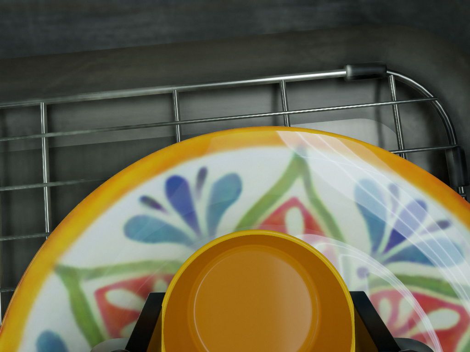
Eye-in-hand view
Question: What translation of the gripper, in its own frame, lands the fingertips on the sink grid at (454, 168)? Say it as you would aloud.
Answer: right by one hundred eight millimetres, then up by forty-nine millimetres, then forward by forty-eight millimetres

